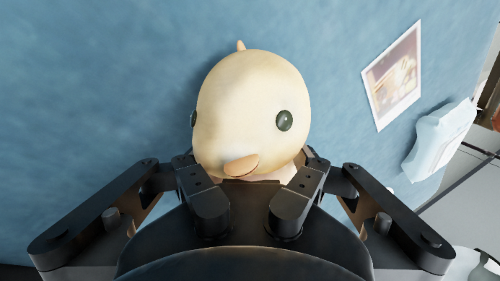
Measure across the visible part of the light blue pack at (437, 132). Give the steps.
True size ~ 18.4 cm
Edge pixels: (409, 179), (457, 101)
Apparent size = sqrt((457 - 409)**2 + (179 - 101)**2) = 92 px
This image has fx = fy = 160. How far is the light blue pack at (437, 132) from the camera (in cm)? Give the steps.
Depth = focal length * true size / apparent size = 160 * 18.4 / 92 = 32.0 cm
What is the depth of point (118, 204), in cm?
7.0
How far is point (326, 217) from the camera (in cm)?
6.4
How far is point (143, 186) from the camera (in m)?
0.096
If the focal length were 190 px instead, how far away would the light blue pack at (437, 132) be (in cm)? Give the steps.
Depth = focal length * true size / apparent size = 190 * 18.4 / 92 = 38.0 cm
